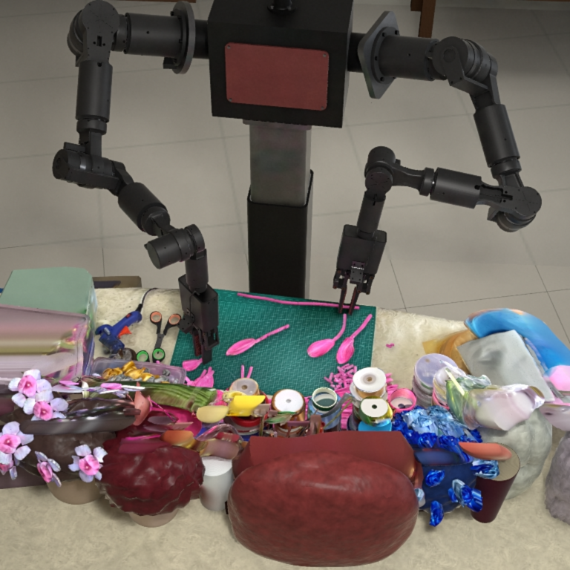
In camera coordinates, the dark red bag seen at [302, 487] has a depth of 6ft.
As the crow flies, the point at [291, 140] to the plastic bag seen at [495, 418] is 3ft.
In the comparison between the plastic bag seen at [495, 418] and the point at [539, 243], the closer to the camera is the plastic bag seen at [495, 418].
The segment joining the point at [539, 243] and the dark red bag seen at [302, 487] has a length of 7ft.
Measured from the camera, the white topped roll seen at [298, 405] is 7ft away.
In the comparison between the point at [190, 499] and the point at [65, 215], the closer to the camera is the point at [190, 499].
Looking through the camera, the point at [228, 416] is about 7ft away.
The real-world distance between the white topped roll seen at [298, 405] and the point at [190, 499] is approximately 1ft.
